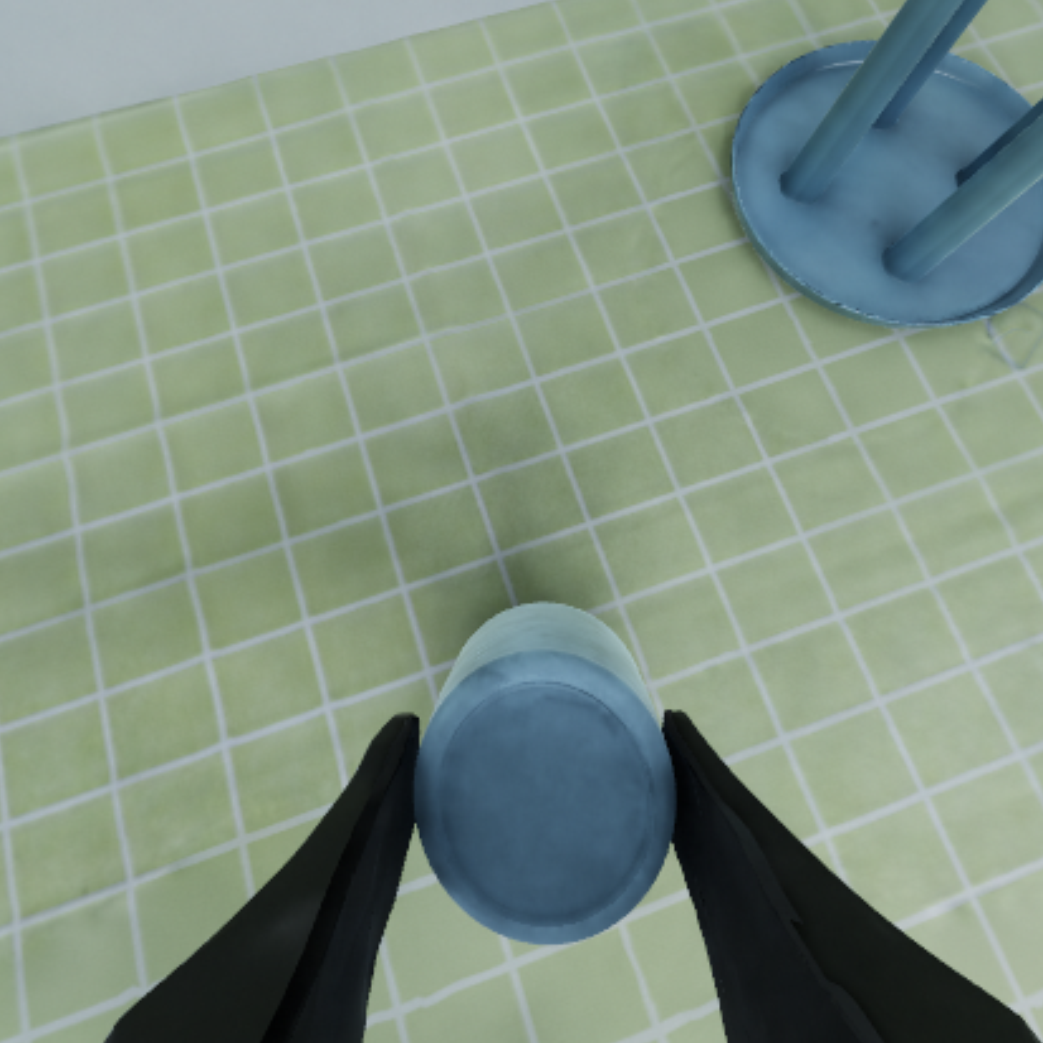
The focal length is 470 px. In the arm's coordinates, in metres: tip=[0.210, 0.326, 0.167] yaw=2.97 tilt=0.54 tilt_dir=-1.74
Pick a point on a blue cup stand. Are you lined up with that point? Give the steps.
Blue cup stand: at (902, 152)
Going straight down, the gripper lands at: (535, 670)
Offset right in the picture ≈ 0.212 m
Offset up in the picture ≈ 0.281 m
Picture right, in the arm's axes = (cos(yaw), sin(yaw)) = (cos(2.97), sin(2.97)) = (-0.985, 0.171)
Picture up, in the arm's axes = (-sin(yaw), cos(yaw)) = (-0.171, -0.985)
Move = offset right × picture right + offset up × picture up = 0.212 × (-0.985, 0.171) + 0.281 × (-0.171, -0.985) = (-0.257, -0.241) m
Goal = tip + move = (0.210, 0.326) + (-0.257, -0.241) = (-0.047, 0.085) m
Distance to move = √((-0.257)² + (-0.241)²) = 0.352 m
Lined up (within 0.02 m)? 0.352 ≥ 0.02, so no
